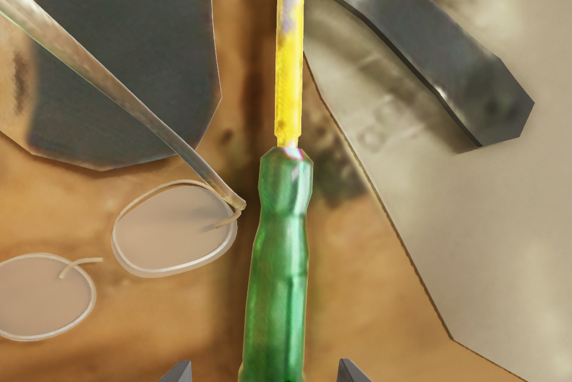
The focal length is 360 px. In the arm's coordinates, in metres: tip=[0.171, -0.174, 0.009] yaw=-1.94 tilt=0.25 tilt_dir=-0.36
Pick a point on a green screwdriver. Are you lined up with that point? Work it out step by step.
Green screwdriver: at (275, 326)
Where the gripper would land: (265, 337)
Gap right in the image ≈ 0.003 m
Gap up in the image ≈ 0.006 m
Image right, in the arm's axes = (cos(yaw), sin(yaw)) = (cos(-1.94), sin(-1.94)) = (-0.361, -0.933)
Image up, in the arm's axes = (-sin(yaw), cos(yaw)) = (0.933, -0.361)
Move = gap right × image right + gap up × image up = 0.003 × (-0.361, -0.933) + 0.006 × (0.933, -0.361) = (0.005, -0.005) m
New position = tip + move = (0.171, -0.174) + (0.005, -0.005) = (0.176, -0.179) m
Length of the move = √(0.005² + (-0.005)²) = 0.007 m
Lined up (within 0.02 m)? 0.007 < 0.02, so yes
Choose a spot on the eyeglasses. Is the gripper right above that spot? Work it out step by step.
Eyeglasses: at (202, 227)
Where the gripper would land: (265, 337)
Gap right in the image ≈ -0.030 m
Gap up in the image ≈ 0.039 m
Image right, in the arm's axes = (cos(yaw), sin(yaw)) = (cos(-1.94), sin(-1.94)) = (-0.361, -0.933)
Image up, in the arm's axes = (-sin(yaw), cos(yaw)) = (0.933, -0.361)
Move = gap right × image right + gap up × image up = -0.030 × (-0.361, -0.933) + 0.039 × (0.933, -0.361) = (0.047, 0.014) m
New position = tip + move = (0.171, -0.174) + (0.047, 0.014) = (0.218, -0.160) m
Length of the move = √(0.047² + 0.014²) = 0.049 m
Lined up (within 0.02 m)? 0.049 ≥ 0.02, so no
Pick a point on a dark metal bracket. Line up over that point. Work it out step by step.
Dark metal bracket: at (431, 55)
Where the gripper would land: (265, 337)
Gap right in the image ≈ 0.059 m
Gap up in the image ≈ 0.111 m
Image right, in the arm's axes = (cos(yaw), sin(yaw)) = (cos(-1.94), sin(-1.94)) = (-0.361, -0.933)
Image up, in the arm's axes = (-sin(yaw), cos(yaw)) = (0.933, -0.361)
Move = gap right × image right + gap up × image up = 0.059 × (-0.361, -0.933) + 0.111 × (0.933, -0.361) = (0.082, -0.095) m
New position = tip + move = (0.171, -0.174) + (0.082, -0.095) = (0.253, -0.269) m
Length of the move = √(0.082² + (-0.095)²) = 0.125 m
Already lined up (within 0.02 m)? 0.125 ≥ 0.02, so no
